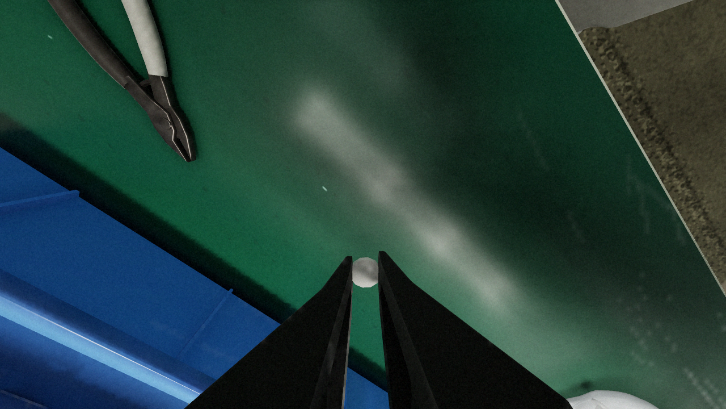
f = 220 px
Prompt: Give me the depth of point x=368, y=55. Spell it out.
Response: five inches

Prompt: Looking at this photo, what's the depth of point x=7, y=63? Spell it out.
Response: five inches

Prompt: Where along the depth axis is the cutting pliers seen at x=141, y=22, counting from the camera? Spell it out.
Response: five inches

